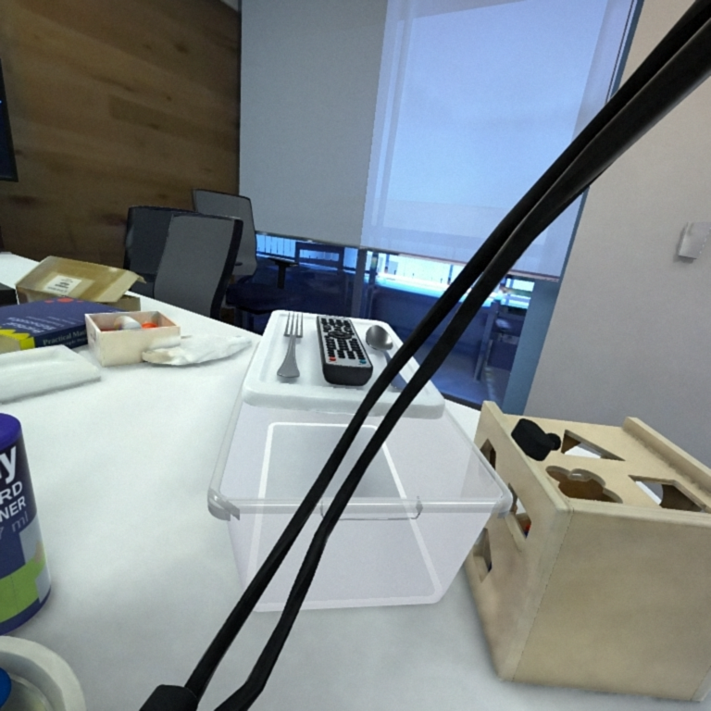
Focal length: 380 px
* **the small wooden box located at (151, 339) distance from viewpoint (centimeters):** 68.6
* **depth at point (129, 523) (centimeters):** 34.4
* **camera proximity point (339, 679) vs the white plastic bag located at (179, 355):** point (339, 679)
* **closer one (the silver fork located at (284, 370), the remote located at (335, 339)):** silver fork
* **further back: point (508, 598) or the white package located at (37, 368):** white package located at (37, 368)
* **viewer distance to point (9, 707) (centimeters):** 18.4
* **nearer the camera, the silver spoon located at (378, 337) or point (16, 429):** point (16, 429)
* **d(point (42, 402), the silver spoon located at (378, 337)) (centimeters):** 47.0
